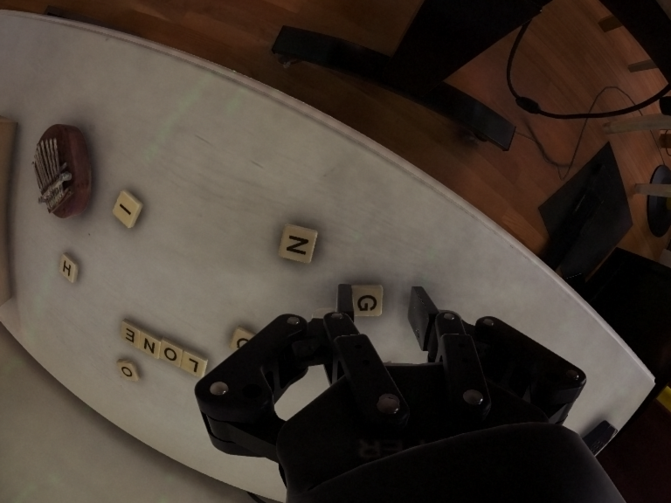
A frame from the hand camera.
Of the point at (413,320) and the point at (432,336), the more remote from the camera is the point at (413,320).
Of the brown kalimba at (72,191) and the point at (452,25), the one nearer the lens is the brown kalimba at (72,191).
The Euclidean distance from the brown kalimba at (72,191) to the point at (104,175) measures 0.026 metres.
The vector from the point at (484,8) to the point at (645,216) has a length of 1.358 metres.
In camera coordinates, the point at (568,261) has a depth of 0.831 metres.
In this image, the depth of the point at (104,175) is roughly 0.158 metres.
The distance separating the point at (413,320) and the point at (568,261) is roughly 1.038 metres.
